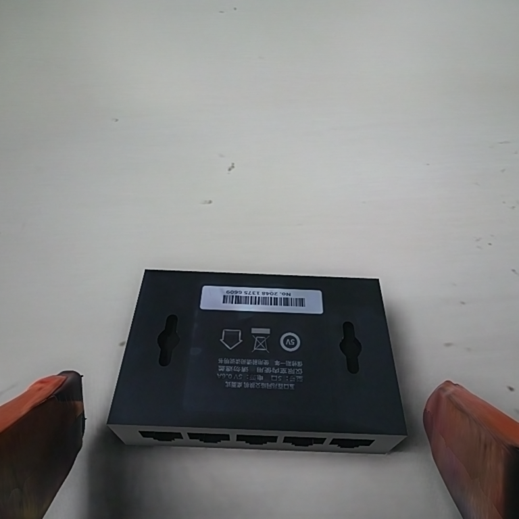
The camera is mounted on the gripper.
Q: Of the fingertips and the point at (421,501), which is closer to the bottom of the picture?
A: The point at (421,501)
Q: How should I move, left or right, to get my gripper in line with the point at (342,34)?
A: Right
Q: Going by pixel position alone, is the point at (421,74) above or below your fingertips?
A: Above
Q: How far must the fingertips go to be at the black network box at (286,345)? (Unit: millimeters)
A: 19 mm
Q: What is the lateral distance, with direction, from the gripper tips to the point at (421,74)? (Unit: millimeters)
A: 109 mm to the right
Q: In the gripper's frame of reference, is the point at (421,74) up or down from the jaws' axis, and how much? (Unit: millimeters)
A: 120 mm up
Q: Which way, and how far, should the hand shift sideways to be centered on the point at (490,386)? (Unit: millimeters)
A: 82 mm to the right
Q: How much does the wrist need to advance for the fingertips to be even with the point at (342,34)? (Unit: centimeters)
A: 24.0 cm
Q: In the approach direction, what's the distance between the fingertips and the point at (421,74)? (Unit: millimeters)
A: 196 mm
